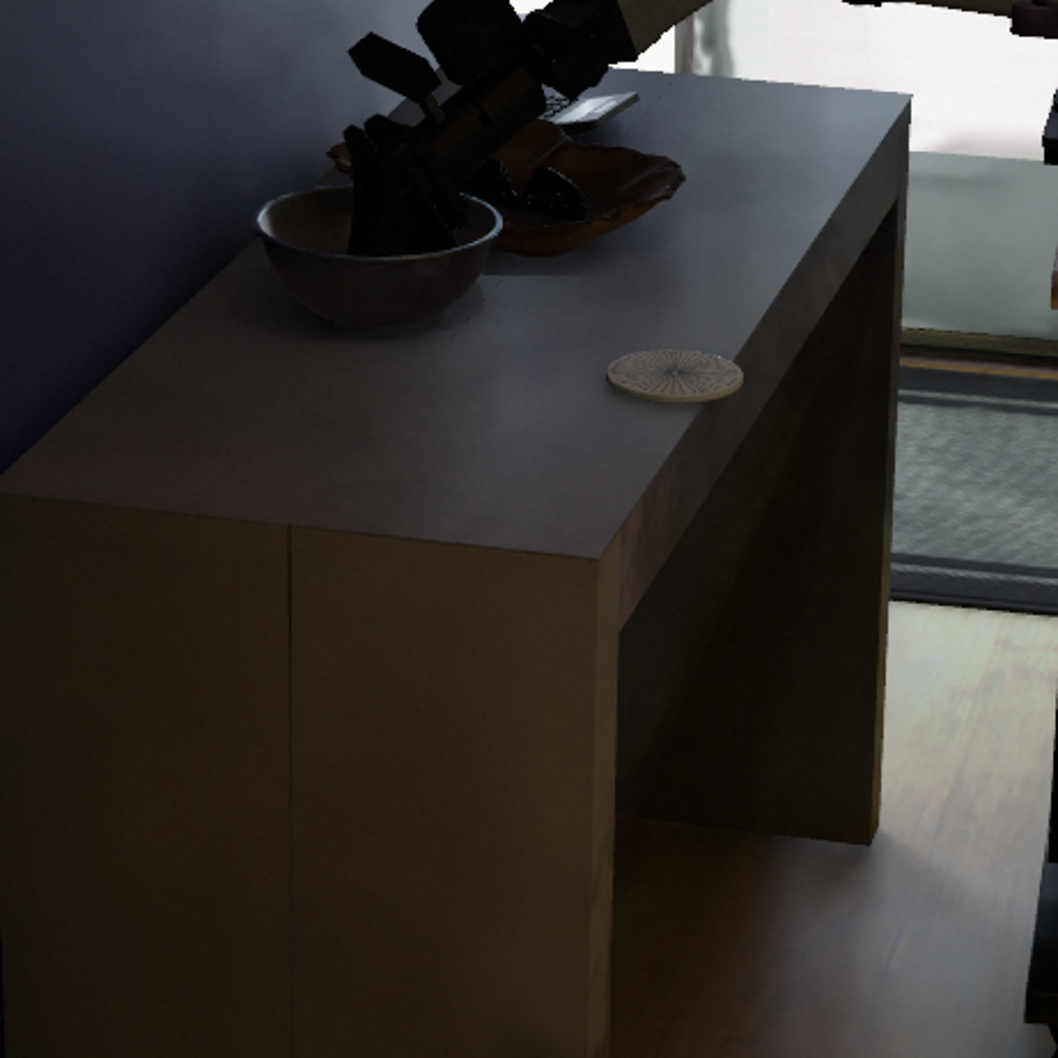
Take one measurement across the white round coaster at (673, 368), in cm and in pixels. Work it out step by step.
True span ≈ 10.4 cm
Edge pixels: (605, 376), (743, 376)
Apparent span = 743 - 605 = 138 px
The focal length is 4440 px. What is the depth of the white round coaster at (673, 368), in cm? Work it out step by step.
Depth = focal length * true span / apparent span = 4440 * 10.4 / 138 = 334.6 cm
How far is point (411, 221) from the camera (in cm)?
346.6
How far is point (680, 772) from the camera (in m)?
4.384
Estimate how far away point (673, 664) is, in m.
4.343
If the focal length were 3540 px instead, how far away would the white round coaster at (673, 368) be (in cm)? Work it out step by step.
Depth = focal length * true span / apparent span = 3540 * 10.4 / 138 = 266.8 cm
